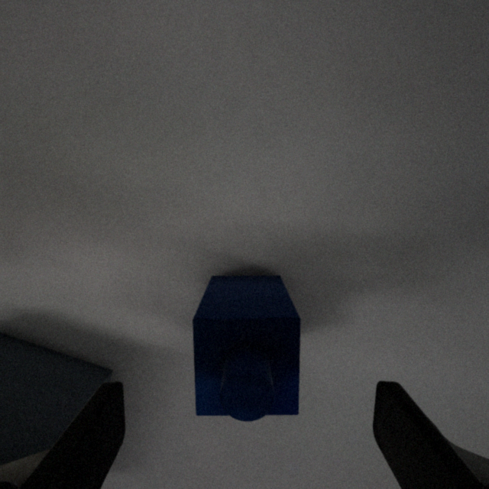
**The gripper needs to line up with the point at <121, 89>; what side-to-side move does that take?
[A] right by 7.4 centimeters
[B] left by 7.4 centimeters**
[B] left by 7.4 centimeters

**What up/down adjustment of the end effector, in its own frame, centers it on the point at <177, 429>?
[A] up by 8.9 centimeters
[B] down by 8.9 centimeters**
[B] down by 8.9 centimeters

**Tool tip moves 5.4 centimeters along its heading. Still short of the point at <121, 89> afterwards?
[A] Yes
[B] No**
[A] Yes

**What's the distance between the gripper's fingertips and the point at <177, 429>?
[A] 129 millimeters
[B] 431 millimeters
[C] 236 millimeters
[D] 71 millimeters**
[A] 129 millimeters

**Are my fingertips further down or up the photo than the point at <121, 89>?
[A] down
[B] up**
[A] down

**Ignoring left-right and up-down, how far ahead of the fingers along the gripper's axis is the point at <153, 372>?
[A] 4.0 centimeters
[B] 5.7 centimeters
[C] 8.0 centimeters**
[C] 8.0 centimeters

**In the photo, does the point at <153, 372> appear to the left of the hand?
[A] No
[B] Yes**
[B] Yes

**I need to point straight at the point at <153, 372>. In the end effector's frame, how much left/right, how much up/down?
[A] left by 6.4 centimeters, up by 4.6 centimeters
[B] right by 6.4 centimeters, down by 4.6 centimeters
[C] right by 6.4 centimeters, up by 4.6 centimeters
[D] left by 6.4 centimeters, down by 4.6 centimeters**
[D] left by 6.4 centimeters, down by 4.6 centimeters

